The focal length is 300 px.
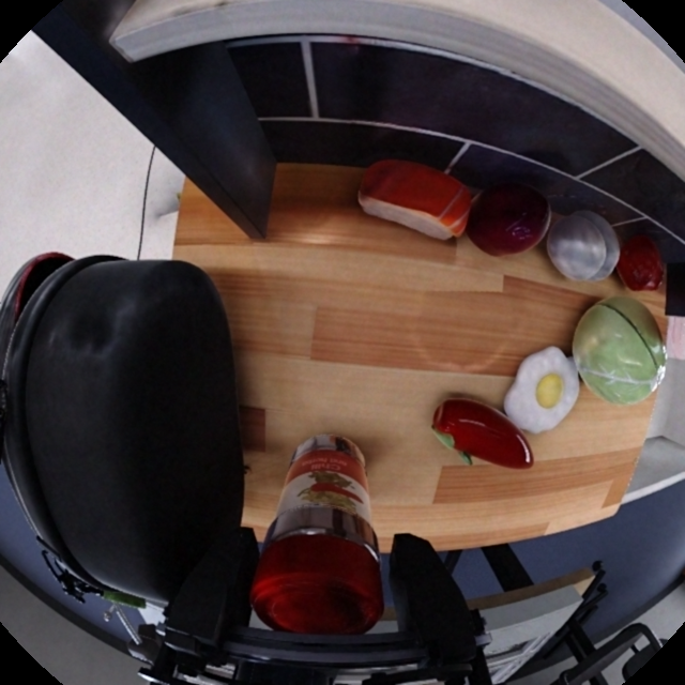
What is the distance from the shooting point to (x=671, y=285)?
0.484 feet

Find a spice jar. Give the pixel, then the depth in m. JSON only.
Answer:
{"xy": [339, 483], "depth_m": 0.117}

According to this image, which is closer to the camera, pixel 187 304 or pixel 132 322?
pixel 132 322

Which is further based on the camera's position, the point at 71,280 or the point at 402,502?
the point at 402,502

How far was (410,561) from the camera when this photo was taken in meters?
0.08

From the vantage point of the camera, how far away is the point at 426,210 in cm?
12.0

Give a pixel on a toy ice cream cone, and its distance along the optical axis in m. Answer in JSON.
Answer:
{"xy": [568, 241], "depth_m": 0.120}

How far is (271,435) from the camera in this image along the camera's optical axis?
6.55 inches

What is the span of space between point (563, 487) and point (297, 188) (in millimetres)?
278

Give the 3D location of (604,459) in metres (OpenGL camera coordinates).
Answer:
(0.216, -0.097, -0.172)

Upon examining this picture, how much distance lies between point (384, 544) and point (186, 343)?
0.18 m

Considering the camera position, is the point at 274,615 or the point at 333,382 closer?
the point at 274,615

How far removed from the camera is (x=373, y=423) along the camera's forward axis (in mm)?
165

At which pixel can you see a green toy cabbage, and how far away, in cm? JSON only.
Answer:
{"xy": [609, 337], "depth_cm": 11.5}

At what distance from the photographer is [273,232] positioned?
15.3 cm

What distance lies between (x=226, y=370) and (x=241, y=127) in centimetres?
10.3

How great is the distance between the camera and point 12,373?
0.167 ft

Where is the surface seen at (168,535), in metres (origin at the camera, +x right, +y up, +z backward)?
(-0.053, -0.059, -0.069)

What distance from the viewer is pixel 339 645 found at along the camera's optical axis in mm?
56

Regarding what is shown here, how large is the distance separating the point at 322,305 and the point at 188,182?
11.2 cm
